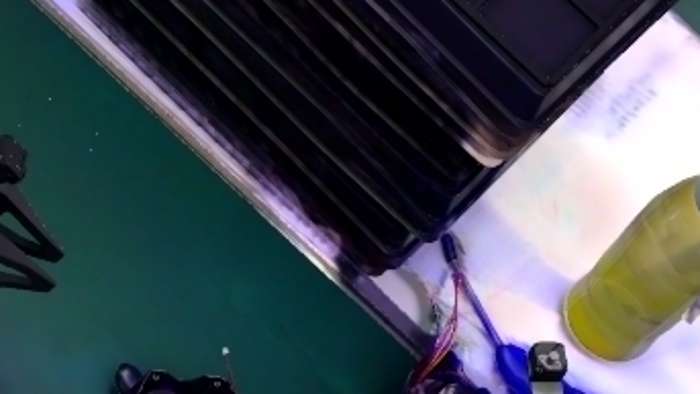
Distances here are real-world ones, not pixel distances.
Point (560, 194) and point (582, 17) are 0.35m apart.
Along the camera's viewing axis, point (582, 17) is 3.00m out.
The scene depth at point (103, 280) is 3.09m.
